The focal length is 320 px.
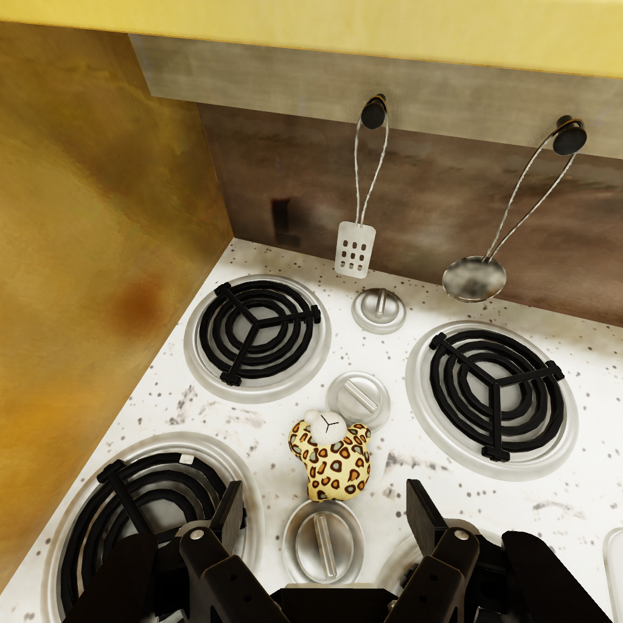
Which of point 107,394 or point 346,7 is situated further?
point 107,394

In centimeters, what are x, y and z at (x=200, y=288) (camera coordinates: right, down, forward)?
(-11.2, -2.4, 32.1)

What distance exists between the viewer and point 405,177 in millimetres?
245

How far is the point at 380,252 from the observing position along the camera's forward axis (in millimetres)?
314

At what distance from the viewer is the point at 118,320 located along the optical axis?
22.6 centimetres

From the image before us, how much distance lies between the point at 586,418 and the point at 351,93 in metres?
0.29

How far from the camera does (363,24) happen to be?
0.215ft

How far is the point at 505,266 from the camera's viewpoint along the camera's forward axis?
0.929ft

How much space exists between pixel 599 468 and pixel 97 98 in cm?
40.3

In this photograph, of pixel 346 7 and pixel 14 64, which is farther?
pixel 14 64

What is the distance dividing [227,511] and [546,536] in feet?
0.69

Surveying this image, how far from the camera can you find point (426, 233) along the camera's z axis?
0.919 feet

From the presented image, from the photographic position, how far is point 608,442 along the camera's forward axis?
0.788 ft

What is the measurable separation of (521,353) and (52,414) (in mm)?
346

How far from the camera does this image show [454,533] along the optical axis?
0.390 feet

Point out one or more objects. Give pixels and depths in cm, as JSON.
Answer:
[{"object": "stove knob", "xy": [381, 316], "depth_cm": 28.5}, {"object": "hanging utensil", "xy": [466, 273], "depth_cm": 23.4}]

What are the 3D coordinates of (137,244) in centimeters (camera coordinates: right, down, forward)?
(-12.4, -4.8, 22.6)

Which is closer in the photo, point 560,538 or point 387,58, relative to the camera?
point 387,58
